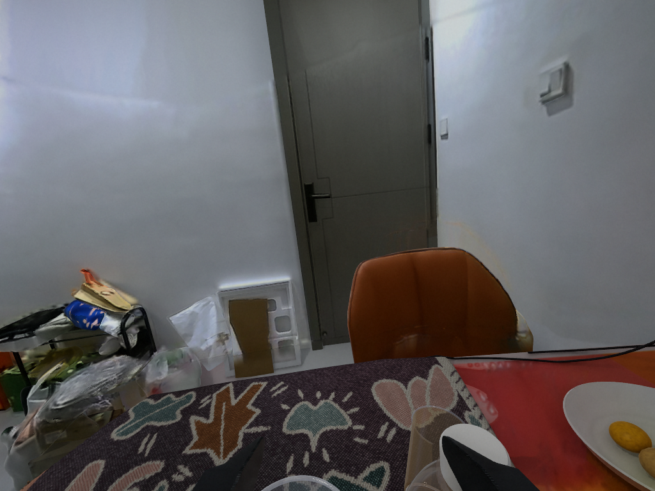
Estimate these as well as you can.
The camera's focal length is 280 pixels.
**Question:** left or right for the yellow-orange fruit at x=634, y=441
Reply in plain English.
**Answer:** Horizontally, the yellow-orange fruit at x=634, y=441 is offset from the gripper to the right.

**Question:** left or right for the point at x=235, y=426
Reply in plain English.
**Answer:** Horizontally, the point at x=235, y=426 is offset from the gripper to the left.

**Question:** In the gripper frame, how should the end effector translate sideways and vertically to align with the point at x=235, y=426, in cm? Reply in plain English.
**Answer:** To center the point at x=235, y=426 on the tool axis, the gripper moves 16.0 centimeters left and 16.4 centimeters down.

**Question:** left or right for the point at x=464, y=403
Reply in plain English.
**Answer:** Horizontally, the point at x=464, y=403 is offset from the gripper to the right.

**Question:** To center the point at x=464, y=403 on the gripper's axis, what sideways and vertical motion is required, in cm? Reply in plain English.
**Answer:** Aligning the claw with the point at x=464, y=403 in the gripper frame takes 20.1 centimeters right and 12.0 centimeters down.

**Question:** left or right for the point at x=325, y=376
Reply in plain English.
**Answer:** Horizontally, the point at x=325, y=376 is offset from the gripper to the left.

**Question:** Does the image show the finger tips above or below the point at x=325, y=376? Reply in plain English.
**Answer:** In the image, the finger tips are below the point at x=325, y=376.

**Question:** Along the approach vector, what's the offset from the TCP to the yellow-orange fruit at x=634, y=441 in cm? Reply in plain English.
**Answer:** Measured along the approach axis, the fingertips are short of the yellow-orange fruit at x=634, y=441 by 22.4 centimeters.

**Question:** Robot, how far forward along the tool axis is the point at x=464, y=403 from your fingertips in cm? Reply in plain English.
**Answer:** The axial distance from the jaws to the point at x=464, y=403 is 31.9 centimeters.

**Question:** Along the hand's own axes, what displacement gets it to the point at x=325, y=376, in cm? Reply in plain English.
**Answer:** The hand-frame displacement from the fingertips to the point at x=325, y=376 is 1.6 centimeters left, 11.6 centimeters down and 42.0 centimeters forward.

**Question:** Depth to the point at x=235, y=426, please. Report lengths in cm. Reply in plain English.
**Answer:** The estimated depth of the point at x=235, y=426 from the camera is 45.3 centimeters.

